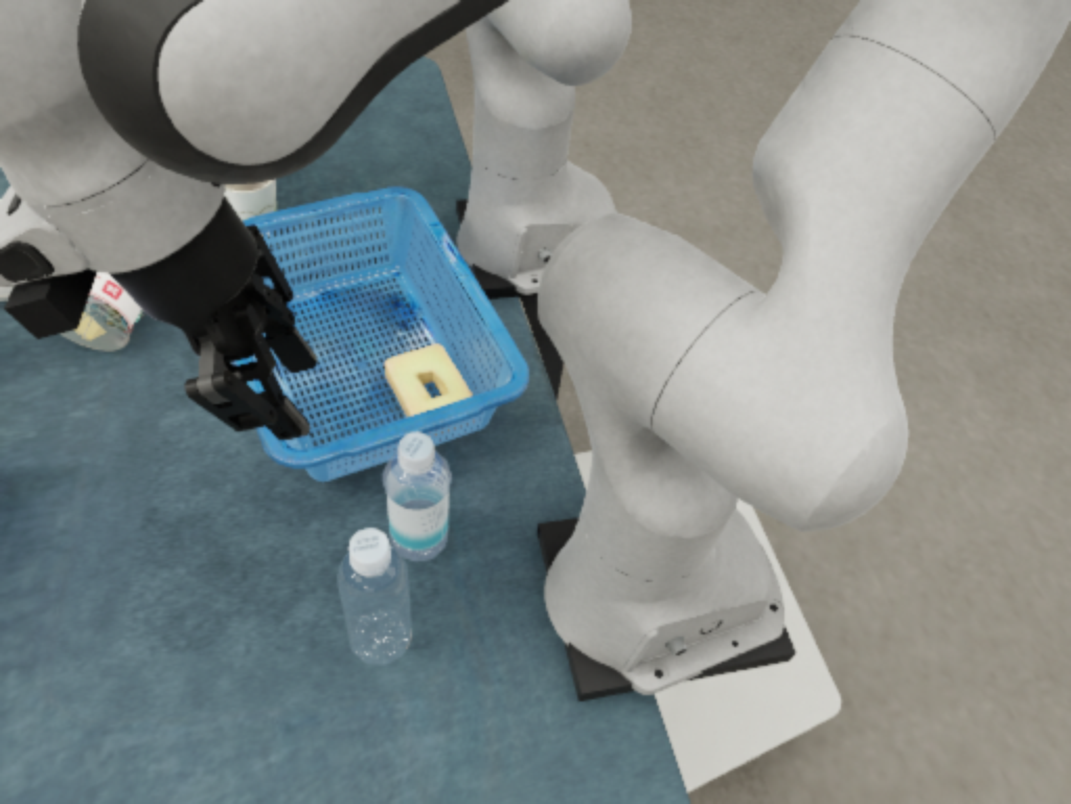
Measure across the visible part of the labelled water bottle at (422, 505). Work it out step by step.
Physical size ≈ 5.2 cm
Opposite edges: (387, 505), (447, 505)
Size in pixels = 447 − 387 = 60 px
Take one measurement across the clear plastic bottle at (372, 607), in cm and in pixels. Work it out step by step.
Physical size ≈ 5.3 cm
Opposite edges: (343, 614), (409, 600)
Size in pixels = √((409 − 343)² + (614 − 600)²) = 67 px
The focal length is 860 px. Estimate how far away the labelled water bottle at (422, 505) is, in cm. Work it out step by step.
Depth = focal length × physical size / size in pixels = 860 × 5.2 / 60 = 74.5 cm
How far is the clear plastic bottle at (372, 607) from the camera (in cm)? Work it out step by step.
Depth = focal length × physical size / size in pixels = 860 × 5.3 / 67 = 68.0 cm
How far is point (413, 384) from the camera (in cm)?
92.5
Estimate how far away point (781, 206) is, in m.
0.484
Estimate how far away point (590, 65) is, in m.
0.785
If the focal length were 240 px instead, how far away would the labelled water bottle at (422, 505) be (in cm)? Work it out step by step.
Depth = focal length × physical size / size in pixels = 240 × 5.2 / 60 = 20.8 cm
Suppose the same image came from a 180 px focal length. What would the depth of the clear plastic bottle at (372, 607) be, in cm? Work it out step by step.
Depth = focal length × physical size / size in pixels = 180 × 5.3 / 67 = 14.2 cm
